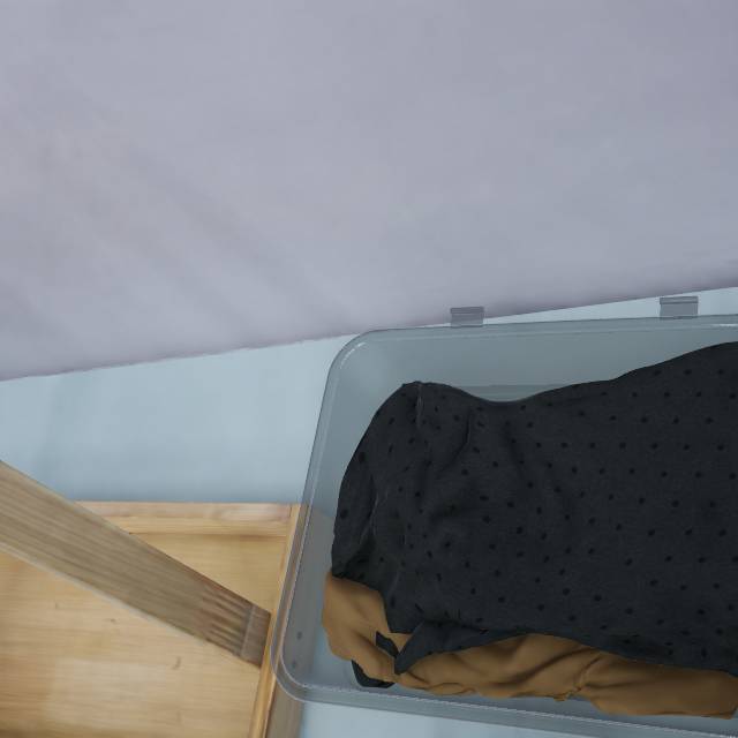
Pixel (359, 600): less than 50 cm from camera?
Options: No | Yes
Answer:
No
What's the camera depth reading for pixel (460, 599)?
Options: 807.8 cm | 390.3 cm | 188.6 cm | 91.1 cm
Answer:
91.1 cm
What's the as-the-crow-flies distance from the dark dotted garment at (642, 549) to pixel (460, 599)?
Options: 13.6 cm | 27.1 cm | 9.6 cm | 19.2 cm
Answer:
13.6 cm
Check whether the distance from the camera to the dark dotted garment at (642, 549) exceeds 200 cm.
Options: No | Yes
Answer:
No
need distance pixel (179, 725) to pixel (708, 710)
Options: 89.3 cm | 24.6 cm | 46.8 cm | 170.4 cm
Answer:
46.8 cm
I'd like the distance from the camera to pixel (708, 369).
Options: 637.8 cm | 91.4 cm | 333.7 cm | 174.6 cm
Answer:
91.4 cm
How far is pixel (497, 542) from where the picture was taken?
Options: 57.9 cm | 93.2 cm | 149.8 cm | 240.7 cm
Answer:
93.2 cm
